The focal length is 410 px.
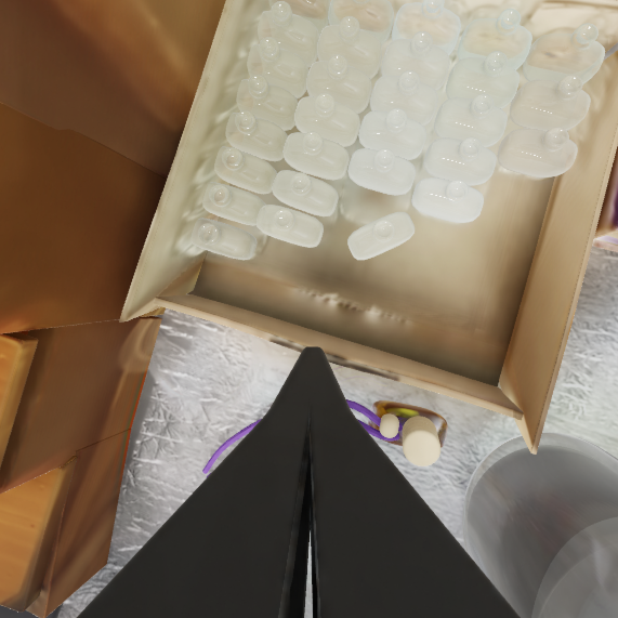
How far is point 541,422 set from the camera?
18.0cm

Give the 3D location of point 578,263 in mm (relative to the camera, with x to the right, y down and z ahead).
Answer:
(124, -24, 178)

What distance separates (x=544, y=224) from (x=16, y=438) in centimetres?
29.6

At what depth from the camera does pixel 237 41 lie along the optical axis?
0.207 meters

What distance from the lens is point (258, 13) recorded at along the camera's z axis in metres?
0.219

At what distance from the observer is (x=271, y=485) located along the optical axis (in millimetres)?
57

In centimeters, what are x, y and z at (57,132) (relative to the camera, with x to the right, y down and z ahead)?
(-9.0, -6.6, 14.4)

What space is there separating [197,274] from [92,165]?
10.8cm

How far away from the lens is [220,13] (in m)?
0.202

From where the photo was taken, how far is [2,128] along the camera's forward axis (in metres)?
0.126

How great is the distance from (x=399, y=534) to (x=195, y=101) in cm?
20.4

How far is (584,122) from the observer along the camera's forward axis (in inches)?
8.27

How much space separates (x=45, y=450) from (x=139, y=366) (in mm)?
67

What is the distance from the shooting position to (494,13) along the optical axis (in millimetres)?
203

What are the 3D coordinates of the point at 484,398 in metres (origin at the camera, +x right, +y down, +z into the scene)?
(0.088, 0.041, 0.202)

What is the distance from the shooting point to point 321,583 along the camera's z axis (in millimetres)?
44
